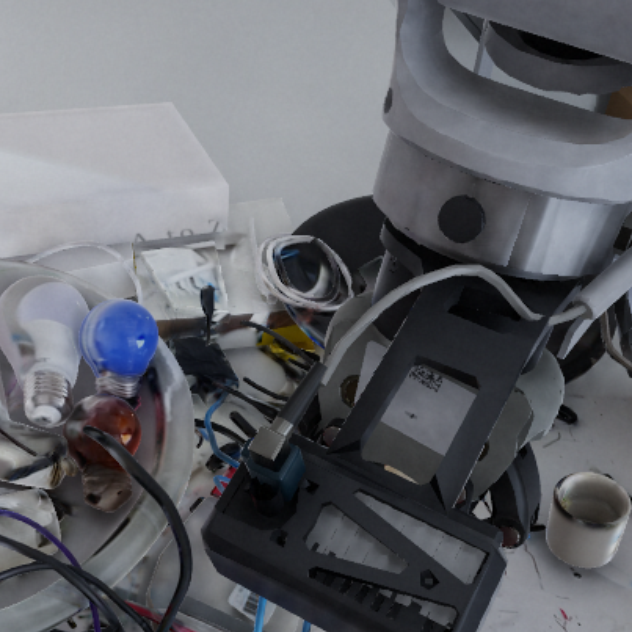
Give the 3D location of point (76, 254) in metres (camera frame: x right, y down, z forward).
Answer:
(-0.174, -0.044, 0.687)

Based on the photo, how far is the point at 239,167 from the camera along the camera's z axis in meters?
0.892

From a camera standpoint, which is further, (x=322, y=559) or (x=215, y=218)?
(x=215, y=218)

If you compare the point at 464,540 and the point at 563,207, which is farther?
the point at 563,207

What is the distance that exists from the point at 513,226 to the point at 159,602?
312mm

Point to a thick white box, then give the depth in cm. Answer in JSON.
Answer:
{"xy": [69, 154], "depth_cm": 72.7}

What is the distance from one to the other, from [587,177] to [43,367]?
376 millimetres

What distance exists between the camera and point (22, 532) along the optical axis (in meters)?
0.483

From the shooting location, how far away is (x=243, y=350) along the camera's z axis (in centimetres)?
67.9

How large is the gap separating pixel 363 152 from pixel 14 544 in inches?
23.95

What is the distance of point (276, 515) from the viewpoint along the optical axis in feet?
0.745

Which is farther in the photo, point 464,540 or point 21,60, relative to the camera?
point 21,60

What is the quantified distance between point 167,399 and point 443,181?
0.334 meters

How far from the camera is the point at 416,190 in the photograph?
26.9cm

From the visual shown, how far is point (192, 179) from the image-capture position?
71.2 cm

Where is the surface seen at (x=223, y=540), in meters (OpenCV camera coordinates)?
(-0.022, 0.053, 0.223)

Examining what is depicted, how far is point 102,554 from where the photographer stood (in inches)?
18.11

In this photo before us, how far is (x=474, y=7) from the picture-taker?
0.872ft

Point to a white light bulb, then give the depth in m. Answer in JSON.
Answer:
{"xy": [41, 308], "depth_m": 0.572}
